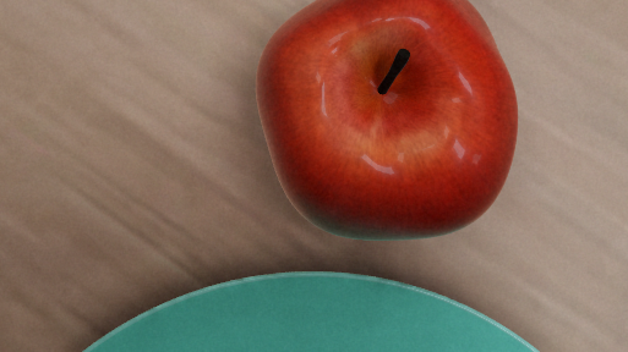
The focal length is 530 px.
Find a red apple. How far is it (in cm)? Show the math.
Location: (403, 131)
Edges: (267, 145), (510, 76)
Size in the image = √((510 − 267)² + (145 − 76)²) = 253 px
Physical size ≈ 6.2 cm
Depth = focal length × physical size / size in the image = 530 × 6.2 / 253 = 13.0 cm
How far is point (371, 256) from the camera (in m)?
0.19
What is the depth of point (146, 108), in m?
0.19
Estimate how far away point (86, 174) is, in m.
0.19
